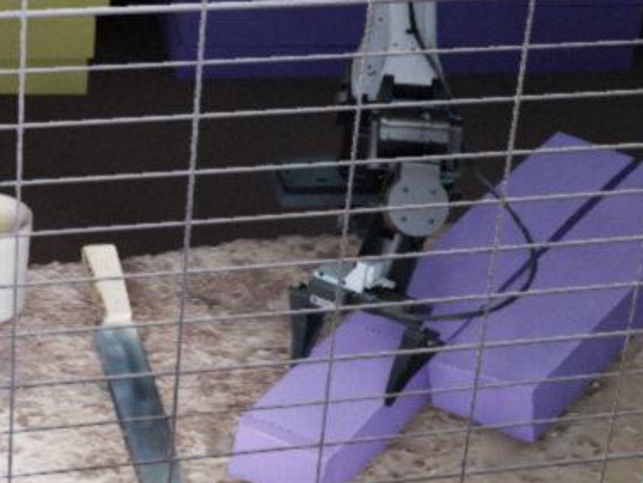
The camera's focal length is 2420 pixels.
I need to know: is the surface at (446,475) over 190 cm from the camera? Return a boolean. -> False
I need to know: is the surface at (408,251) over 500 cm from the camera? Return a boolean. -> False
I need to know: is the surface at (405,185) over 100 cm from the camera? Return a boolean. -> True
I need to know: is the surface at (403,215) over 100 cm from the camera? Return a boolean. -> True
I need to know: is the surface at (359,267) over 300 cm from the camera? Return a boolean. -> False
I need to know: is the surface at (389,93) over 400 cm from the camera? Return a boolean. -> False
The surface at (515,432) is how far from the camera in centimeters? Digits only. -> 235
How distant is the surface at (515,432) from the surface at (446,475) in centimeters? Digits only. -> 122
